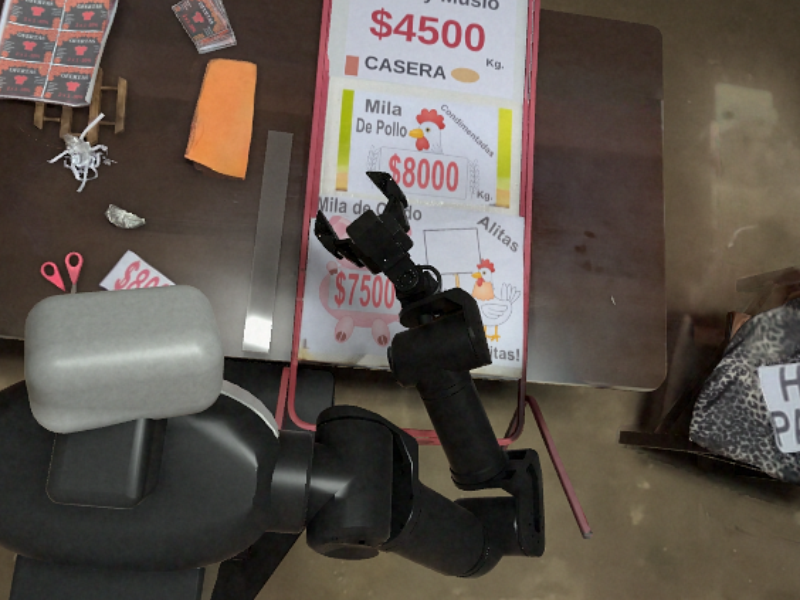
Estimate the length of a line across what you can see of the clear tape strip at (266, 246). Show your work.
Physical size: about 43.2 cm
Edges: (254, 352), (281, 132)
Apparent size = sqrt((281 - 254)^2 + (352 - 132)^2) = 222 px
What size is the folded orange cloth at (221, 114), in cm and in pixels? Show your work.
Physical size: about 23.9 cm
Edges: (213, 177), (230, 59)
Apparent size = sqrt((230 - 213)^2 + (177 - 59)^2) = 119 px
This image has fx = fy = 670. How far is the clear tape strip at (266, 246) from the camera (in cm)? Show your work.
Distance from the camera = focal length * physical size / apparent size = 670 * 43.2 / 222 = 130.4 cm
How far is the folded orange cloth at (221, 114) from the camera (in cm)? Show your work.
Distance from the camera = focal length * physical size / apparent size = 670 * 23.9 / 119 = 134.6 cm
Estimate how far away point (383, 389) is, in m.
2.02
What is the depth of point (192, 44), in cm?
131.6
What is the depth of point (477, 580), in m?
1.97
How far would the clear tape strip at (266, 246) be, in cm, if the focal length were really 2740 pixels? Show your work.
Distance from the camera = focal length * physical size / apparent size = 2740 * 43.2 / 222 = 533.2 cm
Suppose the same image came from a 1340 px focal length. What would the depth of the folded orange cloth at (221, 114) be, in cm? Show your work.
Distance from the camera = focal length * physical size / apparent size = 1340 * 23.9 / 119 = 269.1 cm
